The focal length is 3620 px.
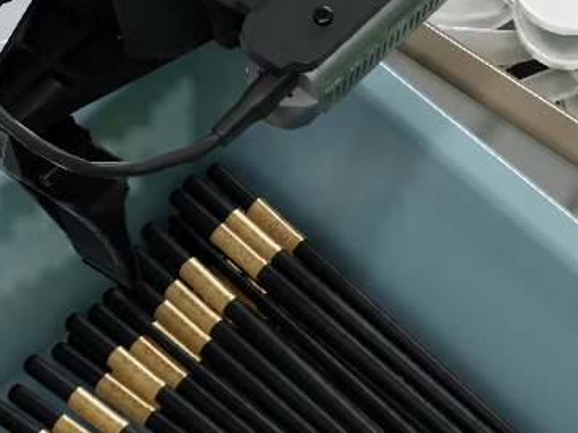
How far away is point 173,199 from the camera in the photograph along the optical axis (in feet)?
3.81

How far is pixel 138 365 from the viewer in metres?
1.15

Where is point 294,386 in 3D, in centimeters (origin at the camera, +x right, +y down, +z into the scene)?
(0.2, 5.3, 113.5)

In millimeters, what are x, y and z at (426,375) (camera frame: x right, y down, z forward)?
(43, 50, 1136)

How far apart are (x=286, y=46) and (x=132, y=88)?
0.18 m

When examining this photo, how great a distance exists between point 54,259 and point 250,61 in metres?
0.20

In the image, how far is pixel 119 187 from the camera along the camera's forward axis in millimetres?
1011

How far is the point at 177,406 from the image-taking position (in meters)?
1.14

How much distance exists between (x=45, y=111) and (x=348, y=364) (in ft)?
0.64

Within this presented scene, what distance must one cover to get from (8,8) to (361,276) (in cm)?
15.7

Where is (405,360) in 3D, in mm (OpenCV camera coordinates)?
(37, 45, 1137)

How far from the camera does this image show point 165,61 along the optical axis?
3.290 feet

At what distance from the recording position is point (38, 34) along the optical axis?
3.332 ft

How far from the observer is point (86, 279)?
1154 mm

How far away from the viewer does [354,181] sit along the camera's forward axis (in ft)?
3.76

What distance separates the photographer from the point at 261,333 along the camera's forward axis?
3.740ft
